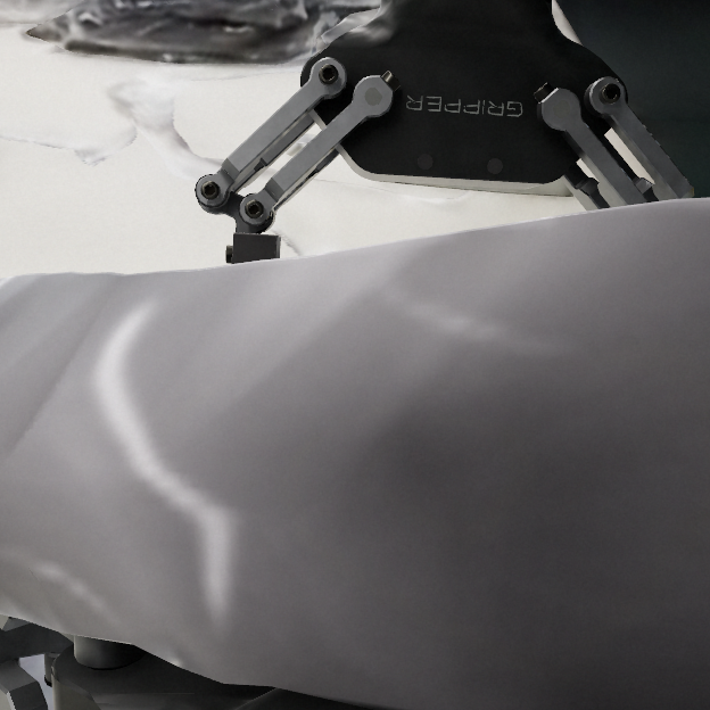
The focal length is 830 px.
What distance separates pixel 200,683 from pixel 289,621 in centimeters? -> Around 3.9 centimeters.
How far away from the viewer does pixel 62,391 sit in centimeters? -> 9.5 centimeters, roughly.
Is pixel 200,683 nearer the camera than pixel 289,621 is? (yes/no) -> no
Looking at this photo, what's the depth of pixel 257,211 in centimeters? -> Maybe 23.4 centimeters.
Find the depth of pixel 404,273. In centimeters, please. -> About 7.4 centimeters.
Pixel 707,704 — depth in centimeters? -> I'd say 6.4 centimeters.
